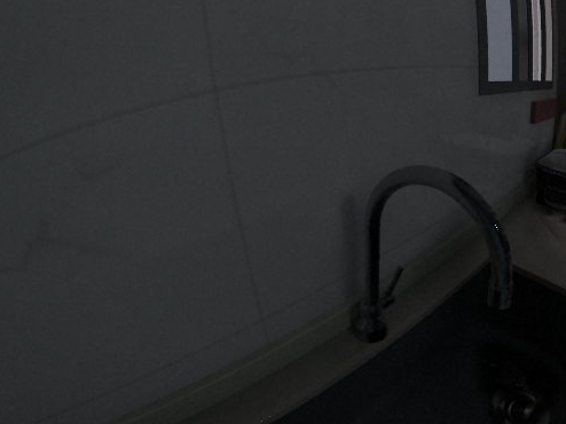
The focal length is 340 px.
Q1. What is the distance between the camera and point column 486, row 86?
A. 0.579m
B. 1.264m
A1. A

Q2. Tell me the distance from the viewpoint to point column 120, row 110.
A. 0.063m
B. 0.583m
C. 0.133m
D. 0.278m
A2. D

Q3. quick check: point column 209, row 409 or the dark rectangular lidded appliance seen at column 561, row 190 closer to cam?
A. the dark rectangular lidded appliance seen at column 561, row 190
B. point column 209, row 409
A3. B

